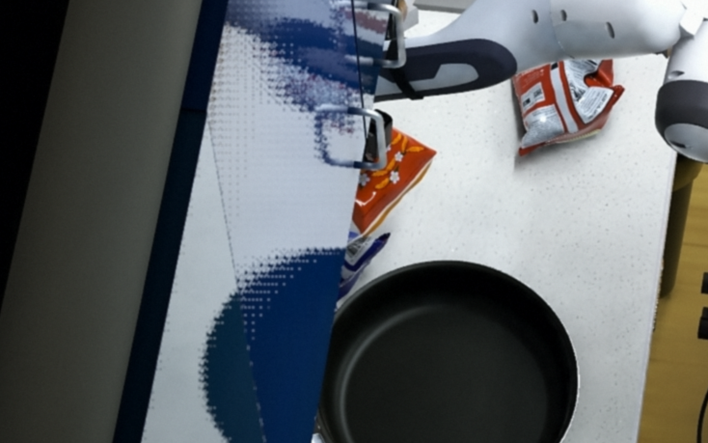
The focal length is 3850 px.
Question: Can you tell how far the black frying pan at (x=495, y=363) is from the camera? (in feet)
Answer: 13.3 ft from the camera.

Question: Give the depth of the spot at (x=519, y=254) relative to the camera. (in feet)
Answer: The spot at (x=519, y=254) sits about 13.5 ft away.

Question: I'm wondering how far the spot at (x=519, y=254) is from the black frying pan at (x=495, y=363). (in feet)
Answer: I get 0.4 ft.

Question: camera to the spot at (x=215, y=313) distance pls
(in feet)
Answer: That's 9.0 ft.

